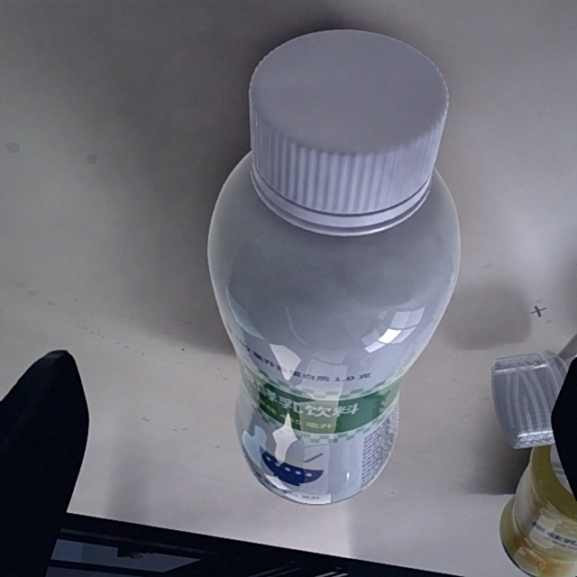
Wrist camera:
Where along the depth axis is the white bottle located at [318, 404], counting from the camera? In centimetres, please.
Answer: 17.0 cm
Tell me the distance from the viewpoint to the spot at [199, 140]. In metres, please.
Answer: 0.169 m
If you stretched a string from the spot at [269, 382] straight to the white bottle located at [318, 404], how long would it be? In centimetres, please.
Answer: 1.5 cm
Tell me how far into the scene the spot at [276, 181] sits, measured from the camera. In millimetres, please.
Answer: 123 mm
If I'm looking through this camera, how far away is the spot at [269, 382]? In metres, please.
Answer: 0.169 m
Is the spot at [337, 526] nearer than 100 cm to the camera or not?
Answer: yes
